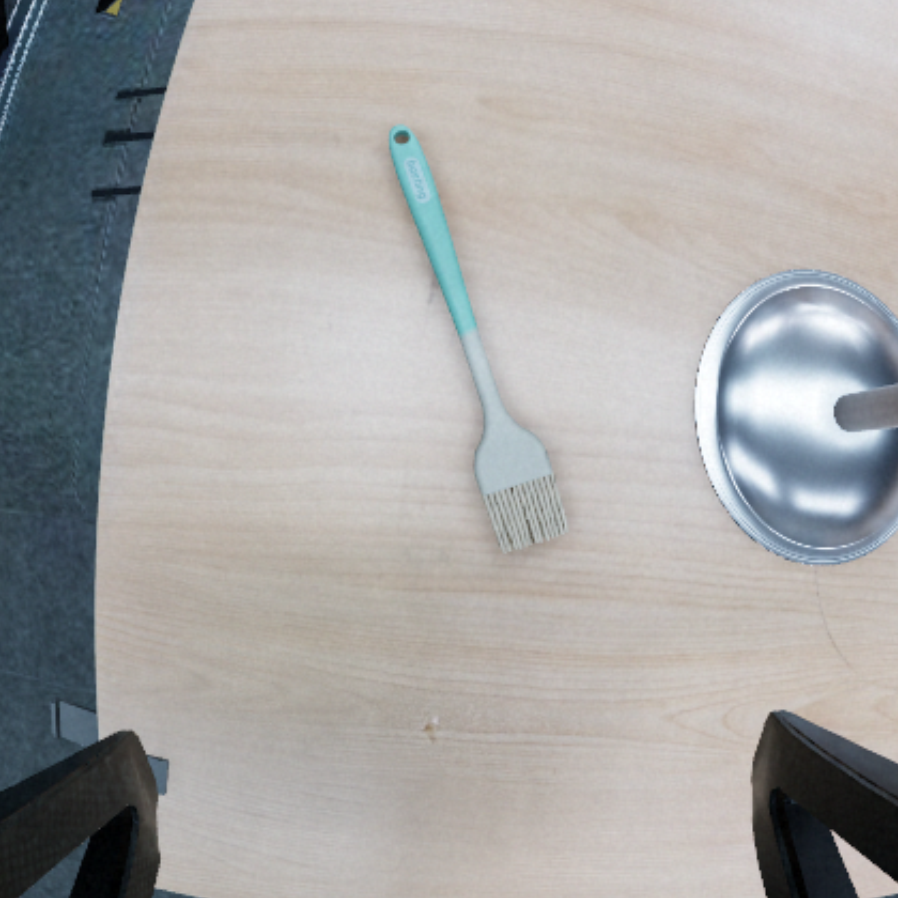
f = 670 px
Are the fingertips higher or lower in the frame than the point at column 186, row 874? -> higher
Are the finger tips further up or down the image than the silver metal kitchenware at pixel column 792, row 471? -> down
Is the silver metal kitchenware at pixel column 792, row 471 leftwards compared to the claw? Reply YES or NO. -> NO
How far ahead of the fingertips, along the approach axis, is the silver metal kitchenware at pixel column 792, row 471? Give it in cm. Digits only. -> 19
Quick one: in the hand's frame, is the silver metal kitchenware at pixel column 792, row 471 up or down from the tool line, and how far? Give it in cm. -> 2 down
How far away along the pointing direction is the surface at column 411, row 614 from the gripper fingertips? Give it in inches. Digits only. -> 7
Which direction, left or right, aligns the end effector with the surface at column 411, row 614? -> left
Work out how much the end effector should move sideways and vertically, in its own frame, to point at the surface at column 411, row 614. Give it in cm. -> 1 left and 8 down
